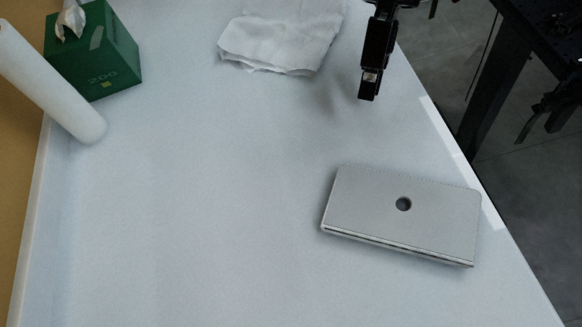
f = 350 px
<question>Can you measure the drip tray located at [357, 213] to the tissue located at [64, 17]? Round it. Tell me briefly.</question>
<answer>Looks like 55 centimeters.</answer>
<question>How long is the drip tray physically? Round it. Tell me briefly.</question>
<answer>It's about 18 centimeters long.</answer>
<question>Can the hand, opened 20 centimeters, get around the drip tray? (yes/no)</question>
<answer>yes</answer>
